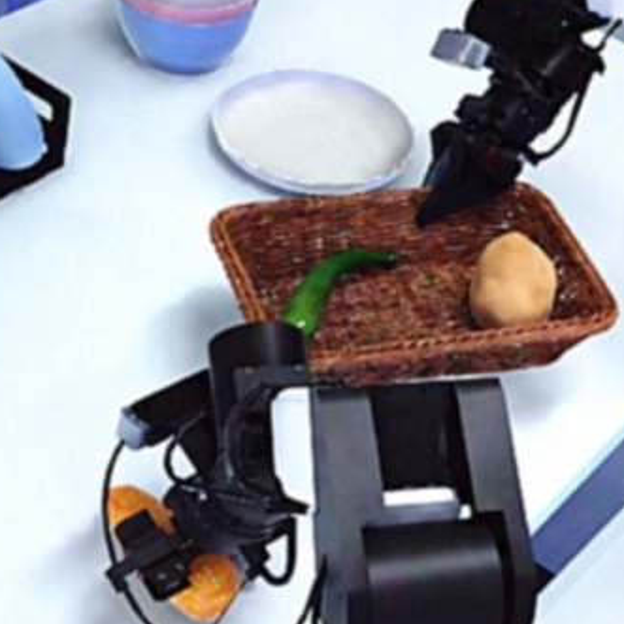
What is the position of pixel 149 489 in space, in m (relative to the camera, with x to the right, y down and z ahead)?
(-0.120, 0.131, 1.258)

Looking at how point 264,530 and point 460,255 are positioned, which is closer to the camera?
point 264,530

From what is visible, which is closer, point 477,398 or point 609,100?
point 477,398

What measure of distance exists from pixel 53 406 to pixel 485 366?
333 millimetres

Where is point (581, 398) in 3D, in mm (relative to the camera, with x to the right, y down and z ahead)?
(224, 72, 1397)

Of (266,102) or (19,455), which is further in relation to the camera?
(266,102)

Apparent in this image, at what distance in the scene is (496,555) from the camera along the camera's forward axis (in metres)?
0.720

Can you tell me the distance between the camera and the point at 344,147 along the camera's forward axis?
1.624 metres

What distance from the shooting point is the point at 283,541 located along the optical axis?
1234 mm

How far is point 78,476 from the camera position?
1.259 metres

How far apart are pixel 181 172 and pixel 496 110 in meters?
0.346

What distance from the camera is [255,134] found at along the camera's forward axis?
1620mm

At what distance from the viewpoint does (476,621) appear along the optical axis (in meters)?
0.715

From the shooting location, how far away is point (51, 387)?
52.27 inches

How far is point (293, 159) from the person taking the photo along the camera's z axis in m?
1.598

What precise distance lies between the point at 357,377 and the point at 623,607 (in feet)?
0.860

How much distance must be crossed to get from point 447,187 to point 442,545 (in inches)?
26.66
